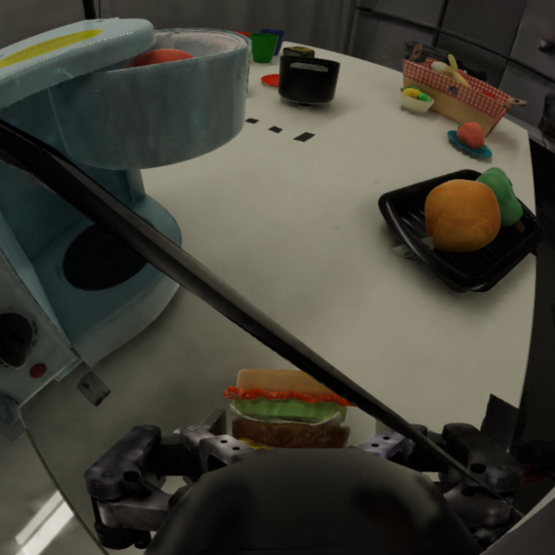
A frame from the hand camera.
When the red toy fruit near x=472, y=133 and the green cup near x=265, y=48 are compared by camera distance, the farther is the green cup.
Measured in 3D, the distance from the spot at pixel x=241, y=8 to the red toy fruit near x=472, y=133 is 1177 millimetres.
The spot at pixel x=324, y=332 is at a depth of 261 millimetres.
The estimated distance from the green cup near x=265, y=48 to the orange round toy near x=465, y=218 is 739 millimetres.
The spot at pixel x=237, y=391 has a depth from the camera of 160 millimetres.
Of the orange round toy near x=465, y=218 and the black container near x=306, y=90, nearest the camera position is the orange round toy.
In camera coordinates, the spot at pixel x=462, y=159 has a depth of 497 millimetres.
